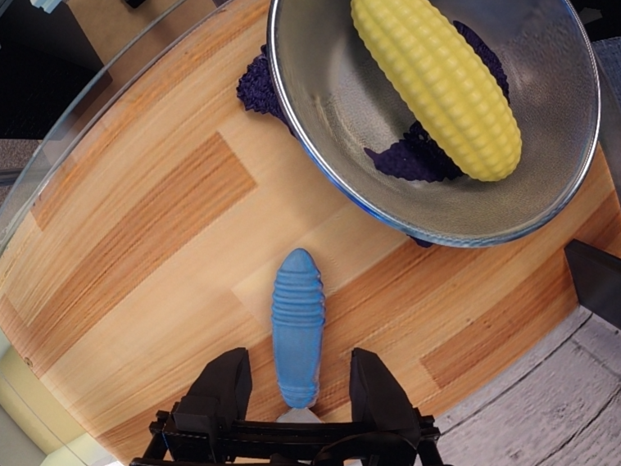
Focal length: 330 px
How far off is the yellow corn cob at (480,146) from whoever took this picture (millimeters)? Answer in JSON. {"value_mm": 97}
Which one is more in the foreground, the surface at (388,85) or the surface at (497,311)? Answer in JSON. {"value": "surface at (388,85)"}
For this image, is the spoon at (290,303) less than 270 millimeters away from the camera? Answer in JSON. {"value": true}
Please report the distance between the lens and the surface at (143,77). Answer in millimeters. Answer in JSON. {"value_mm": 125}
In three-dimensional space, how far apart are the yellow corn cob at (480,146) and the spoon at (290,303) (millimeters)? Answer in JSON. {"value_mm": 95}
Compute the depth of the surface at (401,233) in camera coordinates. Answer in millimeters. Answer in JSON. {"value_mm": 141}
